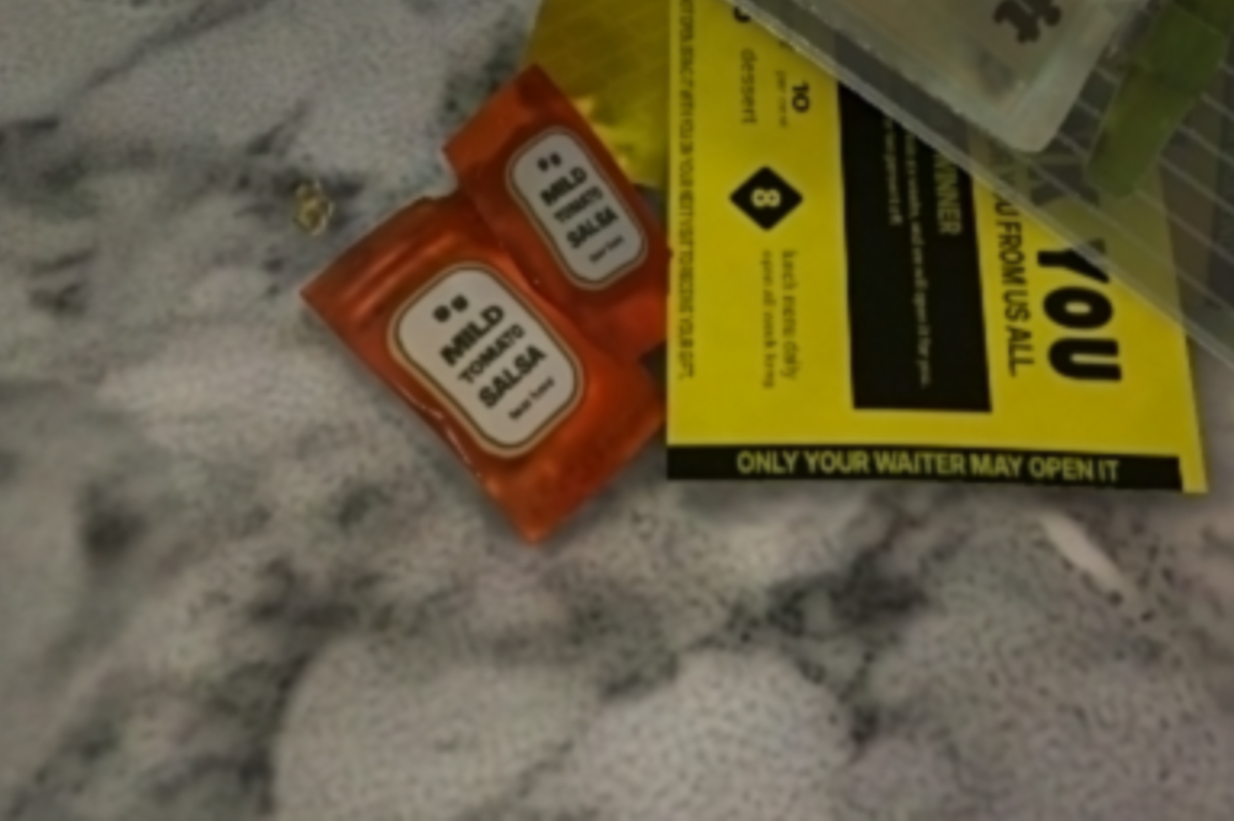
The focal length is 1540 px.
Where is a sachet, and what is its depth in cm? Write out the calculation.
Pixel: (588, 268)
Edges: (511, 260), (630, 181)
Apparent size = √((630 − 511)² + (260 − 181)²) = 143 px
Actual size ≈ 3.0 cm
Distance = focal length × actual size / apparent size = 1540 × 3.0 / 143 = 32.3 cm
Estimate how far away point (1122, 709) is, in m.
0.276
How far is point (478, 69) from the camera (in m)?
0.327
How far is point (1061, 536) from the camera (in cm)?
28.9
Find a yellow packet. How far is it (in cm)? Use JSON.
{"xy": [884, 297], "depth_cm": 30.5}
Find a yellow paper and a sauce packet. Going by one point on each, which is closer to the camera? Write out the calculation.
Yellow paper: pixel (613, 17), depth ≈ 33.2 cm
Sauce packet: pixel (555, 433), depth ≈ 28.8 cm
Compare the depths: 28.8 < 33.2
Closer: sauce packet
